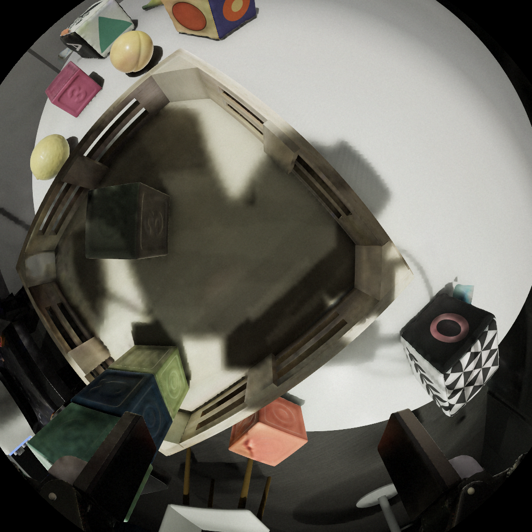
Question: Horizontal alignment with the toy peach requires moving which way, left or right?
Answer: Looks like left.

Question: Tell me how much farther the gripper must advance to line up with the pink cube at [75, 103].
Answer: Roughly 108 mm ahead of the tips.

Question: Straight-line distance, gripper fingertips to the grey block at [135, 214]?
Answer: Distance is 140 mm.

Question: how do i move the hand so it points straight at the wooden box tray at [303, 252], left/right and up/down
Answer: Roughly 31 mm right and 57 mm up.

Question: For a straight-on approach to the pink cube at [75, 103], what lateral and vertical repositioning does the gripper need first?
Answer: 240 mm left and 253 mm up, then it's aligned.

Question: Straight-line distance, gripper fingertips to the spot at pixel [178, 137]?
Answer: About 223 mm from the spot at pixel [178, 137].

